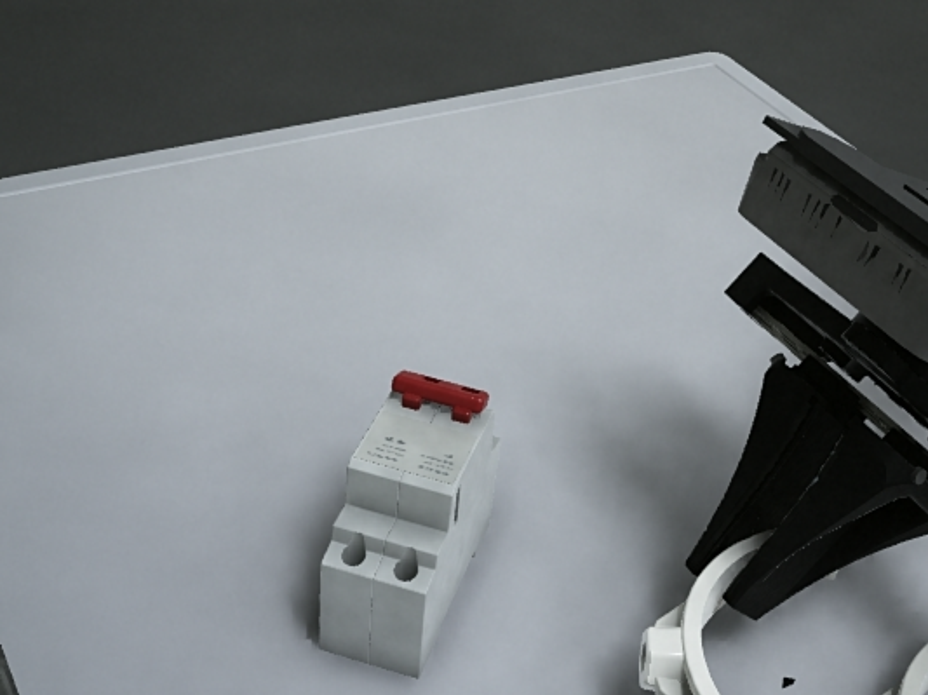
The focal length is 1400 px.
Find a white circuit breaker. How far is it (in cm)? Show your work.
Pixel: (380, 601)
Opposite edges: (372, 665), (449, 381)
Size in pixels = √((449 - 372)² + (665 - 381)²) = 294 px
Physical size ≈ 9.2 cm
Depth = focal length × physical size / size in pixels = 1400 × 9.2 / 294 = 43.8 cm
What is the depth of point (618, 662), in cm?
45.4
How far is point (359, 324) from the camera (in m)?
0.58
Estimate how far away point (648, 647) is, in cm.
41.1
